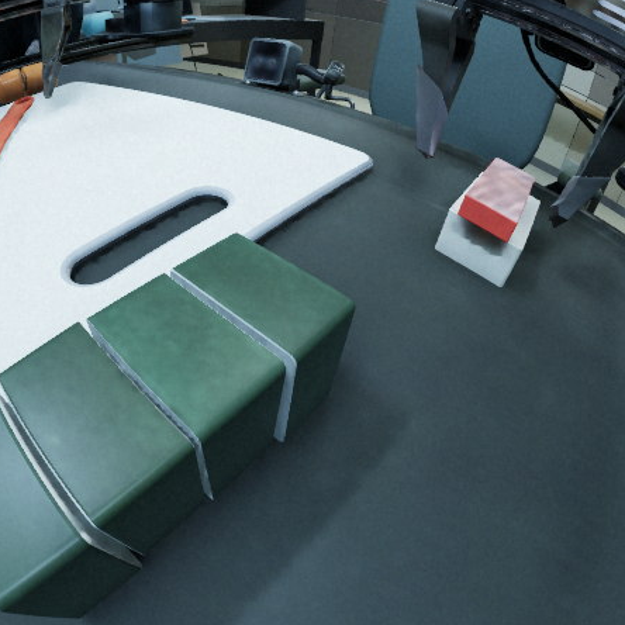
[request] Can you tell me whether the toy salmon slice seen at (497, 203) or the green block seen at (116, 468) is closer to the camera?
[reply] The green block.
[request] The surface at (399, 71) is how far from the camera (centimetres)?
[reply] 77.0 cm.
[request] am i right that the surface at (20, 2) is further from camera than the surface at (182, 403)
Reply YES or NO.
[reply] YES.
